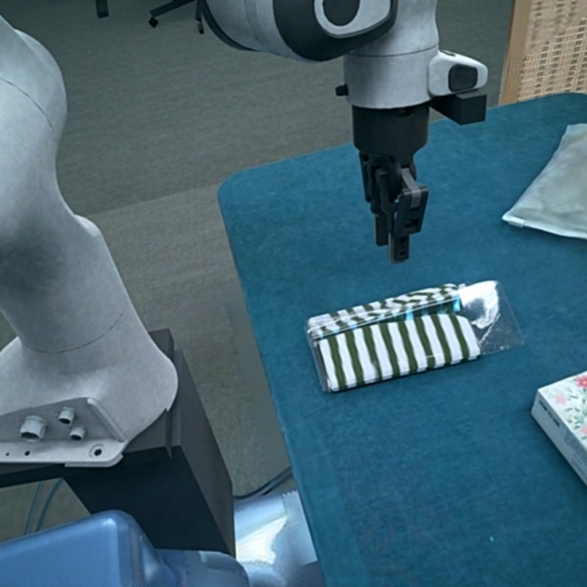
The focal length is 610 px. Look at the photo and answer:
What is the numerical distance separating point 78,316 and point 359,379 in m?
0.307

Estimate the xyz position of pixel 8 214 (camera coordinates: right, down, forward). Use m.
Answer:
(-0.184, -0.051, 0.392)

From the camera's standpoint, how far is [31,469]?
636 mm

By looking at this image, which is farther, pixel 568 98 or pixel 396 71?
pixel 568 98

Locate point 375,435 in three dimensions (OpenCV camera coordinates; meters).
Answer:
(0.087, 0.151, 0.643)

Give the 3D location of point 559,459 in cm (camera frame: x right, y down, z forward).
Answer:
(26.3, 16.4, 60.0)

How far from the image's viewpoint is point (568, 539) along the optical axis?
54.5 centimetres

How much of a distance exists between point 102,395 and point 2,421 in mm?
121

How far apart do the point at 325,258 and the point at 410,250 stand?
0.118m

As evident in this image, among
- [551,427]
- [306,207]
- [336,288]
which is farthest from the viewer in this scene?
[306,207]

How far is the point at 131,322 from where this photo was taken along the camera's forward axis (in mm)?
611

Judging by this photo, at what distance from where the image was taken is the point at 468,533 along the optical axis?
0.559 meters

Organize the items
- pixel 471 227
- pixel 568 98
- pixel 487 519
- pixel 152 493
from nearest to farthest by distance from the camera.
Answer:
pixel 487 519 < pixel 152 493 < pixel 471 227 < pixel 568 98

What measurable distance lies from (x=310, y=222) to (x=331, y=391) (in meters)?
0.314

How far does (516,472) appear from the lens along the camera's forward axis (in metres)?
0.595

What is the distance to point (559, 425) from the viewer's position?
0.589 m

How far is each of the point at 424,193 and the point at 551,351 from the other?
0.264m

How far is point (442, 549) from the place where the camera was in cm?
55.2

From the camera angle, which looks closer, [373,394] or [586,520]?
[586,520]

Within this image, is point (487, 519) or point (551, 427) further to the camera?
point (551, 427)

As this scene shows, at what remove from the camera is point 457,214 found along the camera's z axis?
2.915 feet

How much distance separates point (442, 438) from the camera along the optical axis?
63.1cm

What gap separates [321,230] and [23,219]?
1.776 ft
